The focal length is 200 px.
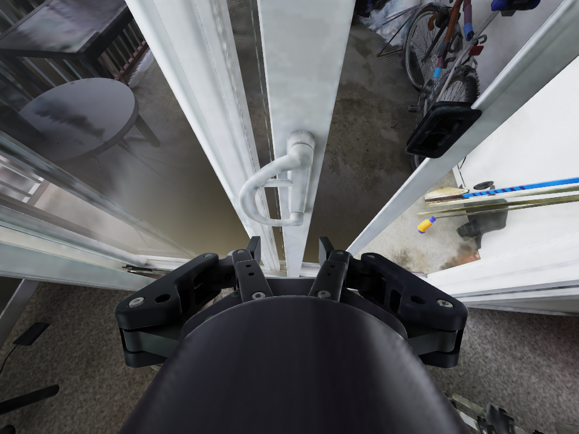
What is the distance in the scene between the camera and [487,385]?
3.164 feet

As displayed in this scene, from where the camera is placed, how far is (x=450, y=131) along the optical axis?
297 millimetres

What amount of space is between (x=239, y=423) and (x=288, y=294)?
0.068 metres

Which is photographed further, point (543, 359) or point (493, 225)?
point (493, 225)

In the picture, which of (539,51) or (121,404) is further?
(121,404)

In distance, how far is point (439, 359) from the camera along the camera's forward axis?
3.19 inches

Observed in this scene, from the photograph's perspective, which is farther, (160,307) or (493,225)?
(493,225)

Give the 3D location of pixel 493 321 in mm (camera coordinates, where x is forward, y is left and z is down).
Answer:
(1080, -1087, 555)

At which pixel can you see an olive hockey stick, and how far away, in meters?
(567, 198), 0.753 meters

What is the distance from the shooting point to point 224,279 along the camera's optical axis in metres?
0.127

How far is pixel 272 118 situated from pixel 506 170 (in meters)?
1.648

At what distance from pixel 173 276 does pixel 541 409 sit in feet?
5.549

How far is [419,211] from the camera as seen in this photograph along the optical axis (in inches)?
57.64

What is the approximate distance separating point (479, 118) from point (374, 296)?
0.310 m

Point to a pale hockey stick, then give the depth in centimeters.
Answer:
(545, 191), 83.5 centimeters

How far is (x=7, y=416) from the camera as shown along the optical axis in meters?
0.931

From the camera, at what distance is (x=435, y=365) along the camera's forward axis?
0.082 metres

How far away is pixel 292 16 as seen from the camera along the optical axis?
121 mm

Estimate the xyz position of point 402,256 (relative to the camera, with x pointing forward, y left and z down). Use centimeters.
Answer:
(132.6, -73.6, 25.7)
